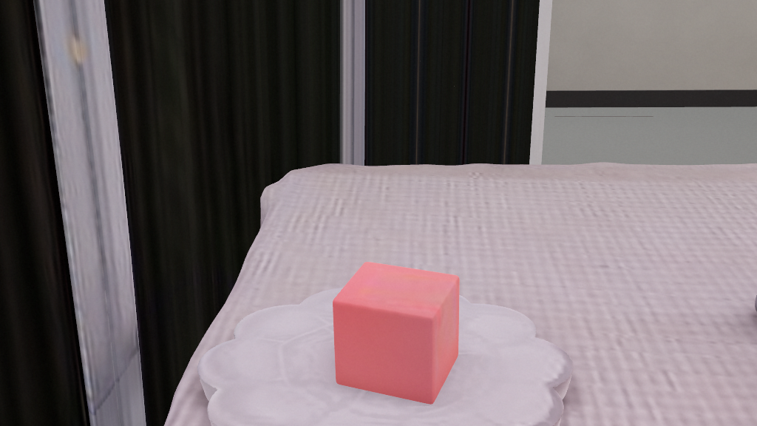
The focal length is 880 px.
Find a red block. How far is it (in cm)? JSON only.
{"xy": [384, 354], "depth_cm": 40.4}
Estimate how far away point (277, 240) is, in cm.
64.2
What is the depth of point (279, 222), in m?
0.677
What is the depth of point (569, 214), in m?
0.693
